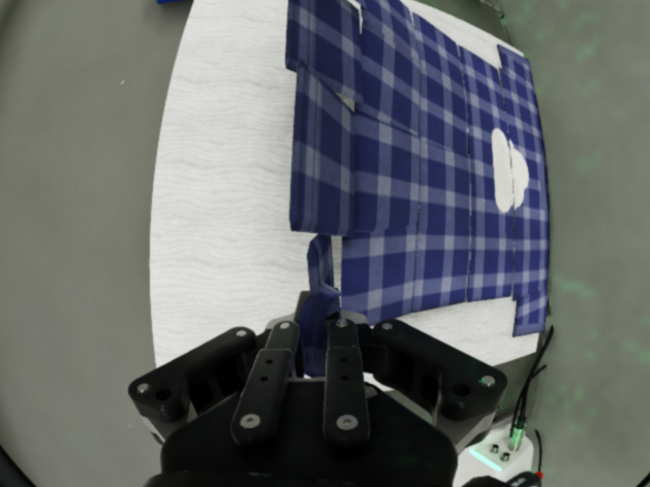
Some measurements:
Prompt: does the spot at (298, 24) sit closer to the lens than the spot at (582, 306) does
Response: yes

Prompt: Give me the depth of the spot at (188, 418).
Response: roughly 0.082 m

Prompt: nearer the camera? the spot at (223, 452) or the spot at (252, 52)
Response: the spot at (223, 452)

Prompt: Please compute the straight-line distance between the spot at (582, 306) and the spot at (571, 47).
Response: roughly 0.470 m

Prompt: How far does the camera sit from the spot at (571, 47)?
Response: roughly 0.319 m

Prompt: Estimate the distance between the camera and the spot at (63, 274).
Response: roughly 0.265 m

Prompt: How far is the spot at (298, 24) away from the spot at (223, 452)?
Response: roughly 0.190 m

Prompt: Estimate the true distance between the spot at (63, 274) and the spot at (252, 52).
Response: roughly 0.336 m

